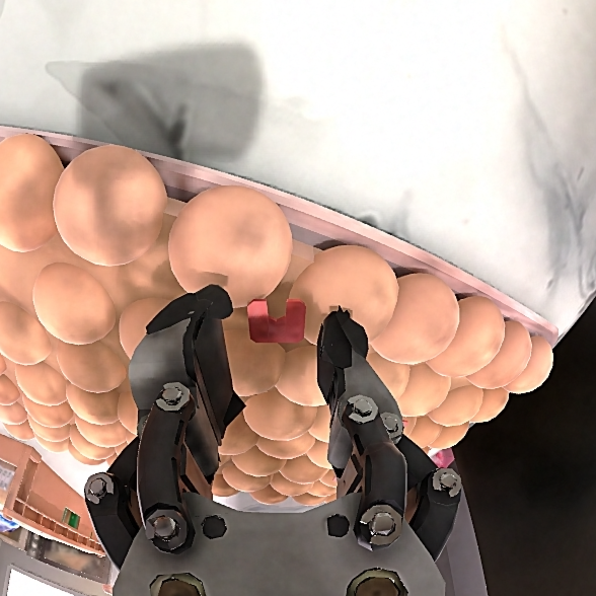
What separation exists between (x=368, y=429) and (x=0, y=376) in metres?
0.279

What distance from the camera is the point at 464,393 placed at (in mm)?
193

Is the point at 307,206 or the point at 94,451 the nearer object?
the point at 307,206

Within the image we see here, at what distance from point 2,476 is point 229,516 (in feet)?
1.731

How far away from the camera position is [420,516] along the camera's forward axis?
2.38 inches

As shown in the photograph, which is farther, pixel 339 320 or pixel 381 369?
pixel 381 369

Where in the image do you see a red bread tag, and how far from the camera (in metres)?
(288, 328), 0.130 metres

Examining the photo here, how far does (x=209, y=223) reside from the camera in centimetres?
10.3

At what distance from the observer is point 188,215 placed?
0.106 meters

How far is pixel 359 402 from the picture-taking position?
79 mm

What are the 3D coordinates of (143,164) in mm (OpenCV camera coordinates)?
(-56, -49, 99)

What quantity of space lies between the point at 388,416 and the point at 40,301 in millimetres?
155

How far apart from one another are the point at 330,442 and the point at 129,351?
105mm

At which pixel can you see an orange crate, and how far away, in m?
(32,487), 0.302 m

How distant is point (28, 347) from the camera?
0.136 metres

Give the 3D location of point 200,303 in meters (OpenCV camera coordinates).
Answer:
(-0.029, 0.002, 0.091)

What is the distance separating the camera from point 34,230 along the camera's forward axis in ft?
0.309

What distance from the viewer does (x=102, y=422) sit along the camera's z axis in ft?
0.583

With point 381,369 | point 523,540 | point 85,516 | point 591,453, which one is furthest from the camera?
point 523,540
